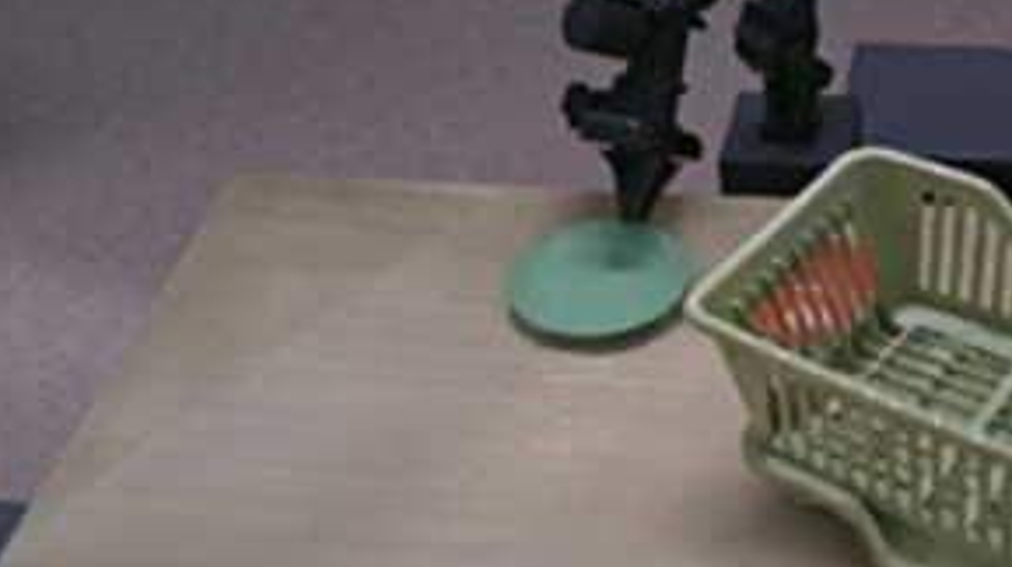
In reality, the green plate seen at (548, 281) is 0.18 m wide.
